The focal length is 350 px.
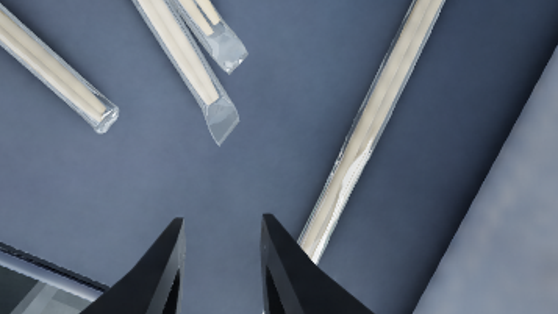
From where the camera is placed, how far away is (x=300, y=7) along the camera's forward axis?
0.572 ft

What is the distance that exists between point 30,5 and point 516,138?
248mm

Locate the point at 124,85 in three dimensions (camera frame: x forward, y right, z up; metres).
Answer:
(0.164, -0.078, 0.036)

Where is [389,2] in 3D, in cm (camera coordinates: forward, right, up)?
(18.3, 5.4, 7.9)

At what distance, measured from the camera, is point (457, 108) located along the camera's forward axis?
20.1 cm

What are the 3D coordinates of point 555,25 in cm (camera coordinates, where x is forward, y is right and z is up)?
(20.3, 14.1, 7.0)

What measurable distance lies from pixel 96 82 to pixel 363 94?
0.14 meters

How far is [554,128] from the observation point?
0.589ft

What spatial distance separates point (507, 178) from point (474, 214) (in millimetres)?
24

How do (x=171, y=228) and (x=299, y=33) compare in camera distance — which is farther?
(x=299, y=33)

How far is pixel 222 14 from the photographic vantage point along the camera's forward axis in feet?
0.55

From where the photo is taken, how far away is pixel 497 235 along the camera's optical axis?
0.601ft

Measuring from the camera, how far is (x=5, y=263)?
173 millimetres

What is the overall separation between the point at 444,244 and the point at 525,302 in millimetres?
57

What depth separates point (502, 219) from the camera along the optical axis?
18.4 centimetres

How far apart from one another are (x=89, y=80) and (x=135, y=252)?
0.09 metres

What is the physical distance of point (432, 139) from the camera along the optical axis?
0.663ft

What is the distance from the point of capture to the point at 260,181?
0.19m

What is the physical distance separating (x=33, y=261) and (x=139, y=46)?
0.416ft
